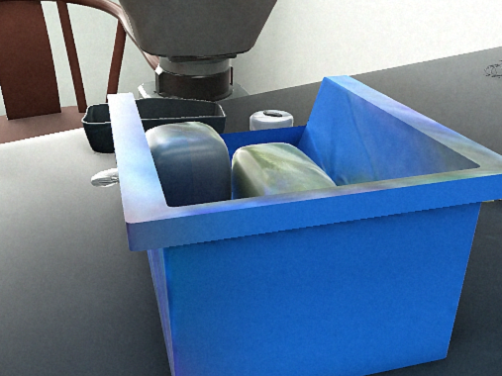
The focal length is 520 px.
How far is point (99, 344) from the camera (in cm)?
21.7
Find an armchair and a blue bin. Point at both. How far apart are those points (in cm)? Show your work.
Armchair: pixel (21, 54), depth: about 141.3 cm
Blue bin: pixel (414, 177), depth: about 16.2 cm
Offset across the image: about 75.9 cm
Depth offset = 141.3 - 16.2 = 125.1 cm
Total distance = sqrt(offset across the image^2 + depth offset^2) = sqrt(75.9^2 + 125.1^2) = 146.3 cm
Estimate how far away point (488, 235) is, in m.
0.288
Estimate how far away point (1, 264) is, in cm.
27.2
